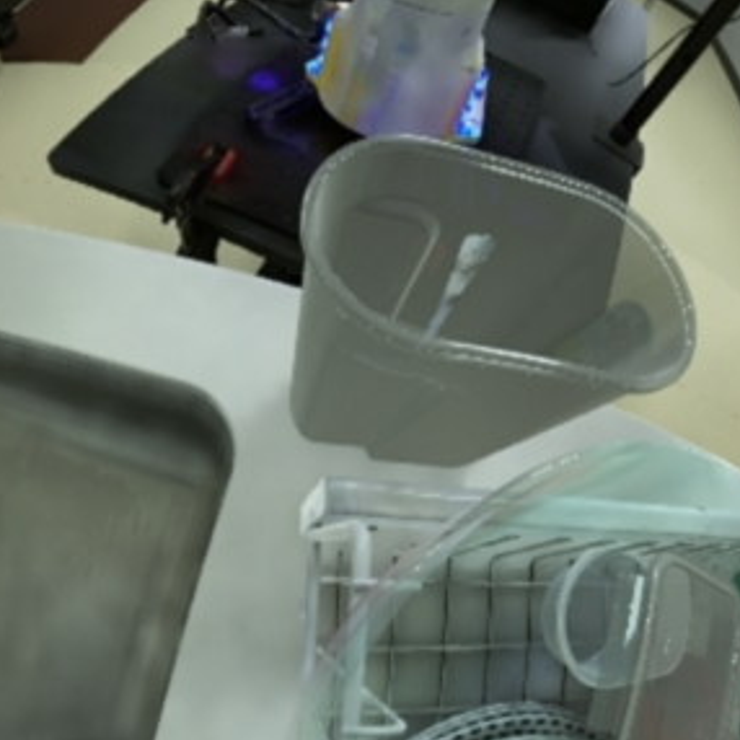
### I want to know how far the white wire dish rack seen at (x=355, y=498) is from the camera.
approximately 20 cm

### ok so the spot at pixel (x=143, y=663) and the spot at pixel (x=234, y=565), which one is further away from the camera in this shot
the spot at pixel (x=143, y=663)

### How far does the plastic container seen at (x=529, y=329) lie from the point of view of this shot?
approximately 31 cm

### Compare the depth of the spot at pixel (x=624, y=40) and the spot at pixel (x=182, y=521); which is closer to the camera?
the spot at pixel (x=182, y=521)

